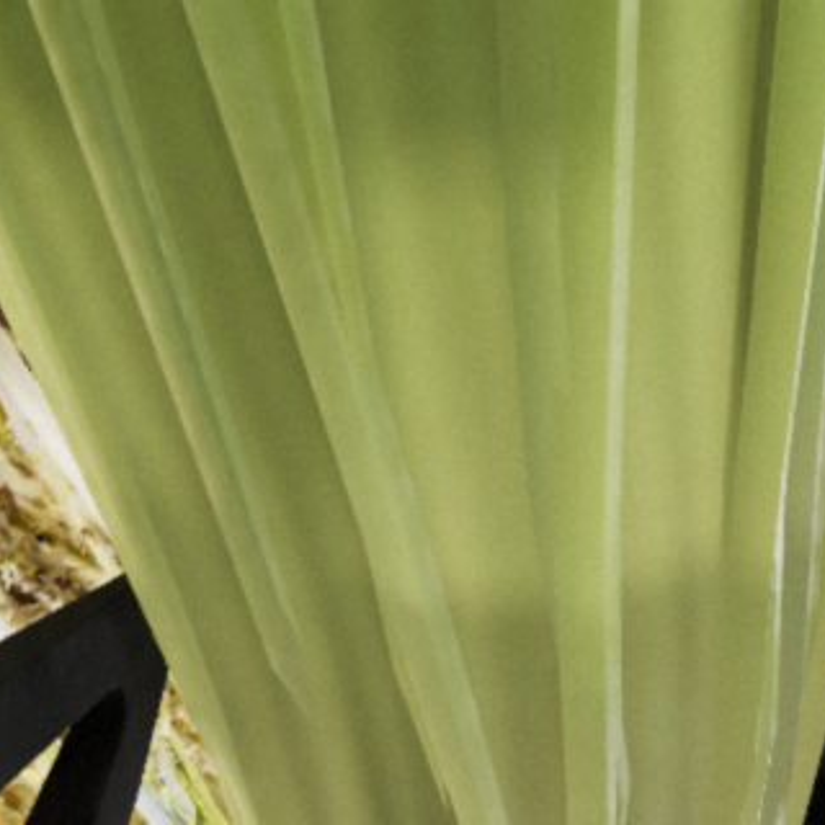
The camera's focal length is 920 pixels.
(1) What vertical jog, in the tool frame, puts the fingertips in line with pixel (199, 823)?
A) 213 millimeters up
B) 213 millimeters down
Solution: B) 213 millimeters down
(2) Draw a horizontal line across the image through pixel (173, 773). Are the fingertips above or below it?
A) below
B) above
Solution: B) above
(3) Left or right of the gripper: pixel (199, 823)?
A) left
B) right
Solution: A) left
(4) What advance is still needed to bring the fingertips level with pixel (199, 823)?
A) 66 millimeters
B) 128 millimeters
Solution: B) 128 millimeters
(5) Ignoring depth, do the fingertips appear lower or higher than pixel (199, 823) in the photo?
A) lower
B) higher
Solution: B) higher
